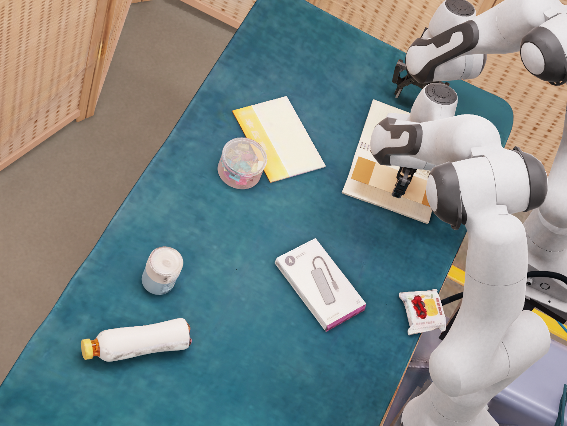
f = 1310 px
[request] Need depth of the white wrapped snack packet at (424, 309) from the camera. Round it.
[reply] 2.9 meters or so.
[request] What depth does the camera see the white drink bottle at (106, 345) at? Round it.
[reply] The depth is 2.6 meters.
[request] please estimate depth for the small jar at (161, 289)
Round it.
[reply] Estimated at 2.8 meters.
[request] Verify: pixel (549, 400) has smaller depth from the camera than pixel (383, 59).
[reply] Yes
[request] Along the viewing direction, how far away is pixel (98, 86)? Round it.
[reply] 3.8 meters from the camera.
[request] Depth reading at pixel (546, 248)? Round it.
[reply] Looks like 2.9 meters.
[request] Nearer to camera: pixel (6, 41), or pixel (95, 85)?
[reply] Pixel (6, 41) sits closer.
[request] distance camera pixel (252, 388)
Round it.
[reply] It's 2.7 meters away.
